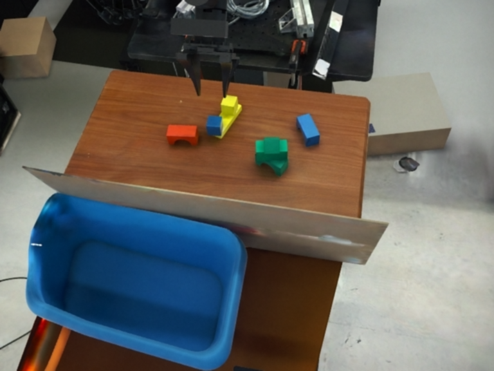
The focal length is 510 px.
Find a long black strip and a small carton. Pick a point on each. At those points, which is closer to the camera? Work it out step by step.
Long black strip: at (313, 64), depth ≈ 117.6 cm
Small carton: at (18, 44), depth ≈ 216.8 cm
Comparison: 117.6 < 216.8
Closer: long black strip
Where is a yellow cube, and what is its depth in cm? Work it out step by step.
Pixel: (229, 107)
Opposite edges: (227, 115), (230, 95)
Size in pixels = √((230 − 227)² + (115 − 95)²) = 20 px
True size ≈ 4.0 cm
Depth = focal length × true size ÷ size in pixels = 510 × 4.0 ÷ 20 = 102.0 cm
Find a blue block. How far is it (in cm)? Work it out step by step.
Pixel: (213, 129)
Opposite edges: (214, 115), (214, 135)
Size in pixels = 135 − 115 = 20 px
True size ≈ 3.9 cm
Depth = focal length × true size ÷ size in pixels = 510 × 3.9 ÷ 20 = 99.5 cm
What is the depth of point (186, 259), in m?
1.027
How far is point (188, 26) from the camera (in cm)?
81.7
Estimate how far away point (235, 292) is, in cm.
84.1
